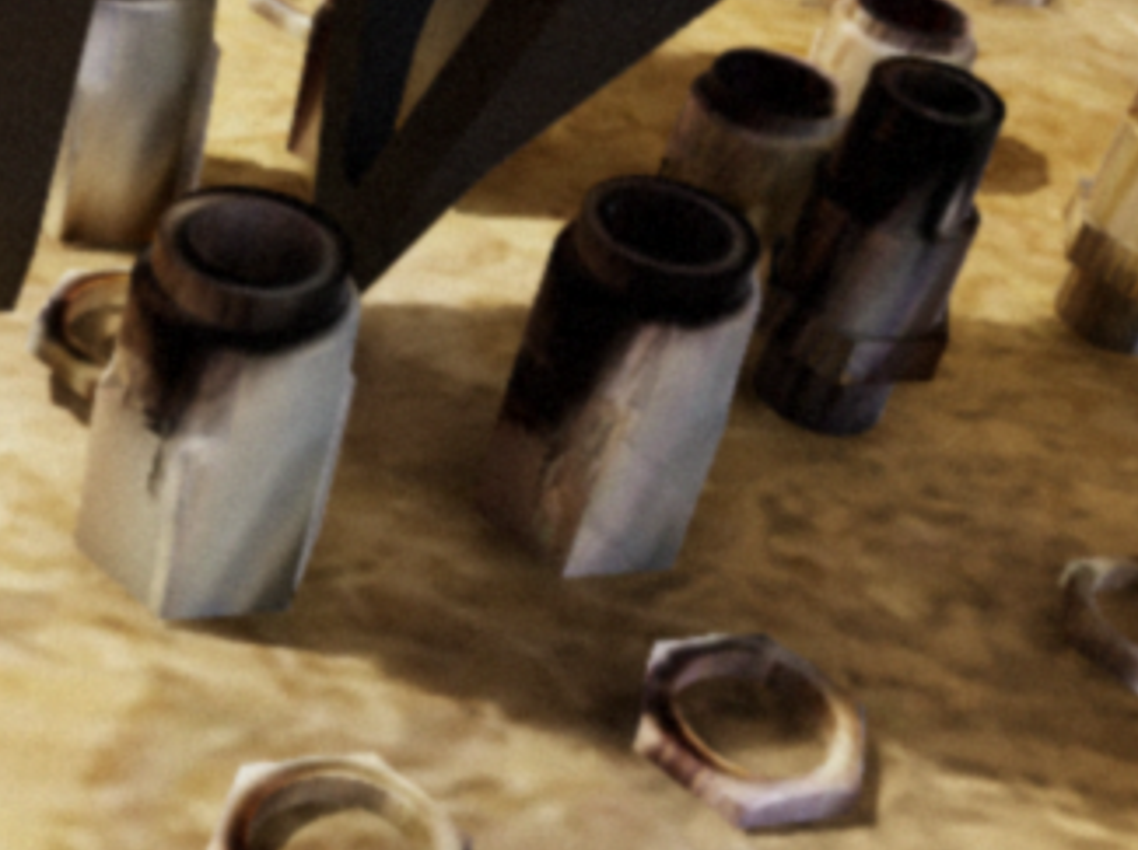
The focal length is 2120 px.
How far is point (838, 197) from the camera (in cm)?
27.6
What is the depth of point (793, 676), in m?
0.248
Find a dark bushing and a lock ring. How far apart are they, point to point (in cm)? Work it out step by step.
Dark bushing: pixel (835, 337), depth ≈ 28.0 cm
Lock ring: pixel (64, 358), depth ≈ 26.8 cm
Difference in the image plane ≈ 10.0 cm
Depth difference = 28.0 - 26.8 = 1.2 cm
Total distance = sqrt(difference in the image plane^2 + depth difference^2) = sqrt(10.0^2 + 1.2^2) = 10.1 cm
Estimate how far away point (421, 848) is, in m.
0.219
